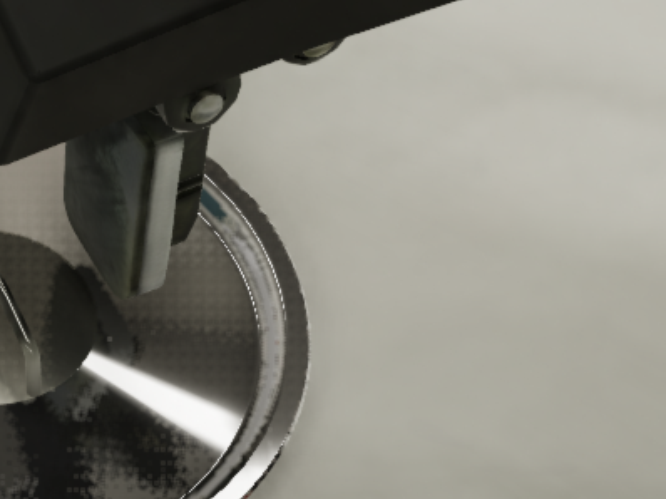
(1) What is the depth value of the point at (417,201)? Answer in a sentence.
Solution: In this image, the depth of the point at (417,201) is roughly 54.9 cm.
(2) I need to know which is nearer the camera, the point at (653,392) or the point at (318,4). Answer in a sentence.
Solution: Of the two, the point at (653,392) and the point at (318,4), the one nearest the camera is the point at (318,4).
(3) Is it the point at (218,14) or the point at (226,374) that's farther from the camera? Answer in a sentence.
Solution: From the camera's viewpoint, the farther of the point at (218,14) and the point at (226,374) is the point at (226,374).
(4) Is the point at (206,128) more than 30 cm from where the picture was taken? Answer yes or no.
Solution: yes
